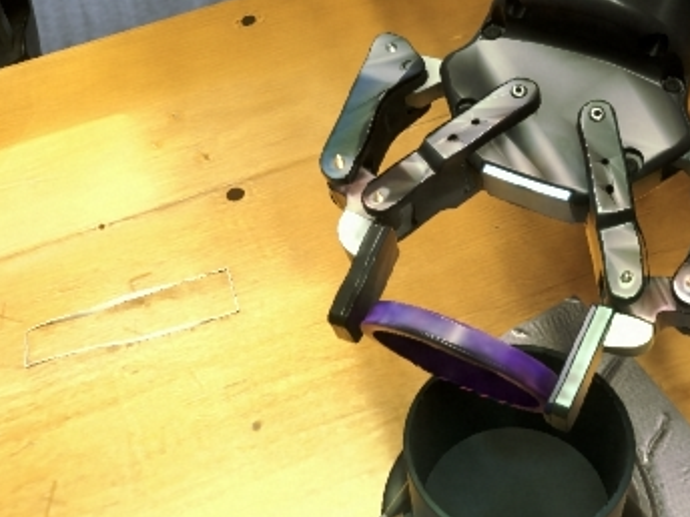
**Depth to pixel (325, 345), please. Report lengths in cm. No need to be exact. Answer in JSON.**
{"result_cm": 49}

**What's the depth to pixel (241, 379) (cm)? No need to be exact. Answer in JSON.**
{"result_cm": 48}

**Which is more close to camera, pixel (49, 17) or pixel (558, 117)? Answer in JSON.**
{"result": "pixel (558, 117)"}

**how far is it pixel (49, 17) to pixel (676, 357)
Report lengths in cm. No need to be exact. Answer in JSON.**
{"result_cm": 178}

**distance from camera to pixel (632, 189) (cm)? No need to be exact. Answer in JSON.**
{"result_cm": 34}

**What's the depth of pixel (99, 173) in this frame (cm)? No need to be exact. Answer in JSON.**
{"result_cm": 57}

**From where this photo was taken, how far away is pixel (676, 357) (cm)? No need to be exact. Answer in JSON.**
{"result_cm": 46}

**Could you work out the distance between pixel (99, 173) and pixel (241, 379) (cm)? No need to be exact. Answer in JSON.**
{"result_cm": 16}

